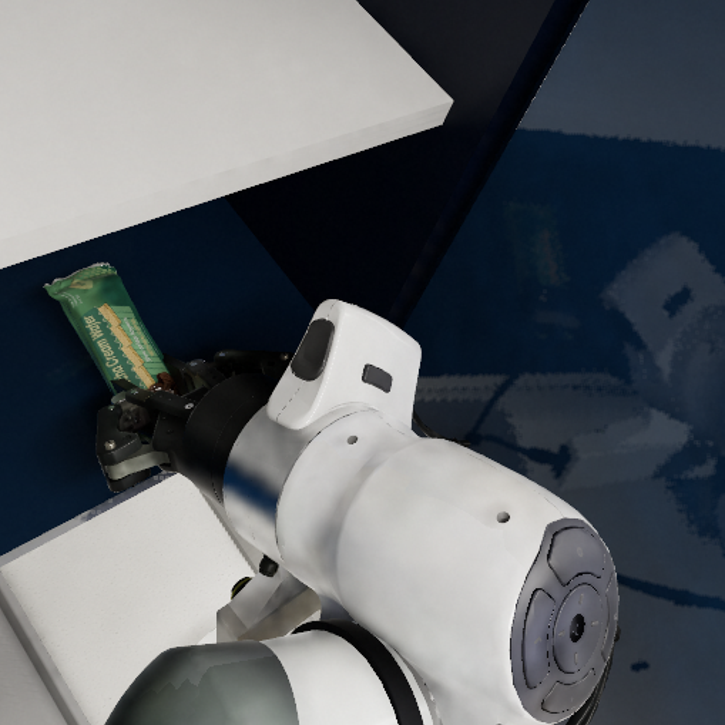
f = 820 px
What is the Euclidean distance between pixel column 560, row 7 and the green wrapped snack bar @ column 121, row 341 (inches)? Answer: roughly 13.3 inches
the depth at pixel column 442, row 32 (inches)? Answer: roughly 18.0 inches
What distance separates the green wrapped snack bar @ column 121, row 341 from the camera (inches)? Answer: roughly 21.4 inches
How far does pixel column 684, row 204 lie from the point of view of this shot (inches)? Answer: roughly 14.0 inches
